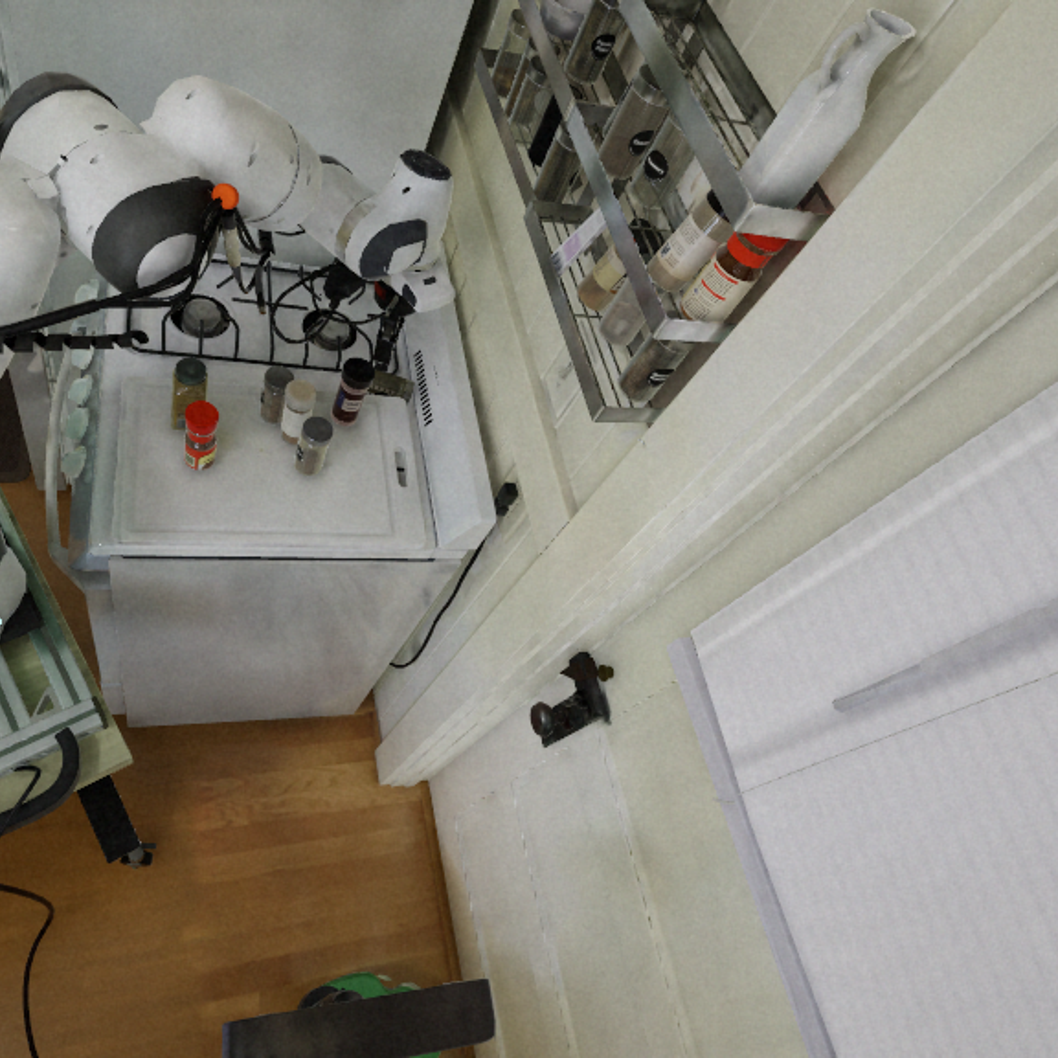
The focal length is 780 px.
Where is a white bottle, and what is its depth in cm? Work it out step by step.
Position in the image: (840, 112)
Edges: (795, 88), (855, 128)
Apparent span = sqrt((855 - 795)^2 + (128 - 88)^2) = 72 px
Physical span ≈ 5.3 cm
Distance from the camera = focal length * physical span / apparent span = 780 * 5.3 / 72 = 57.4 cm
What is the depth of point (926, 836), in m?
0.663
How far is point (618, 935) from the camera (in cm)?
117.6
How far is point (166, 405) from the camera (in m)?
1.190
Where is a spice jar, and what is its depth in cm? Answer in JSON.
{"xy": [686, 259], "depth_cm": 70.8}
